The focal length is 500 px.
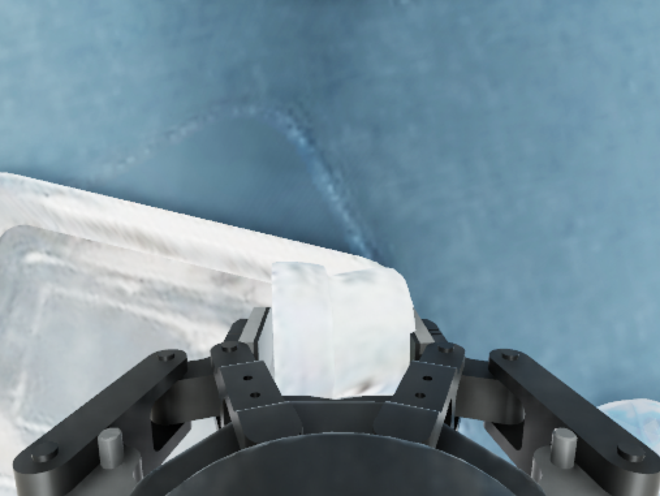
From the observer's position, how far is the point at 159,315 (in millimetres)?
274

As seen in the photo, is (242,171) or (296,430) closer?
(296,430)

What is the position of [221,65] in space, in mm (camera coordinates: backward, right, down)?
(-276, -59, -100)

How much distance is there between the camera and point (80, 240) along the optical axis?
0.903 ft

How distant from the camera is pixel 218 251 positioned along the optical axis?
261mm

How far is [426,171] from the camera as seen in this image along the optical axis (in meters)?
0.274

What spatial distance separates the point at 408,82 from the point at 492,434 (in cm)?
19.1

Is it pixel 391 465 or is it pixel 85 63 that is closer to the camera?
pixel 391 465

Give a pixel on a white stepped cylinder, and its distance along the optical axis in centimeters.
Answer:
(369, 370), 17.3 centimeters

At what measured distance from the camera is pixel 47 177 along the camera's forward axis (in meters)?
0.277

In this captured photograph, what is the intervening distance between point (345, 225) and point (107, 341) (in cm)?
14.5

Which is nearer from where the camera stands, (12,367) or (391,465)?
(391,465)

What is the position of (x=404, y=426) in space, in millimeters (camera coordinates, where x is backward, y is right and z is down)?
(-103, 15, 37)

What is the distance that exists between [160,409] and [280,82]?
18.9cm

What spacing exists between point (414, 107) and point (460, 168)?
1.63 inches

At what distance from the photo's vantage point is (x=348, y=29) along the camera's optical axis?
0.275 metres

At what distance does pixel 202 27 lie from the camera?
0.276 m

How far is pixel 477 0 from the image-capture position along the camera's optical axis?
27.4 centimetres
